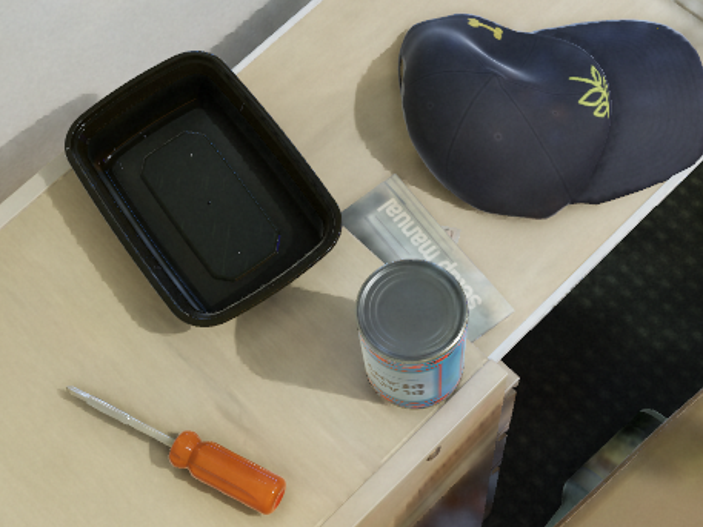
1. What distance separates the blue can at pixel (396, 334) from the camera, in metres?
Maybe 0.773 metres.
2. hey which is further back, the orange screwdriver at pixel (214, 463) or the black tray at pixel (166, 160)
The black tray, I'd say.
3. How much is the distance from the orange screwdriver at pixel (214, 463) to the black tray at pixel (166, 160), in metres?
The distance is about 0.266 metres.
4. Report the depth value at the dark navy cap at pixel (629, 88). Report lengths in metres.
About 0.961 metres from the camera.
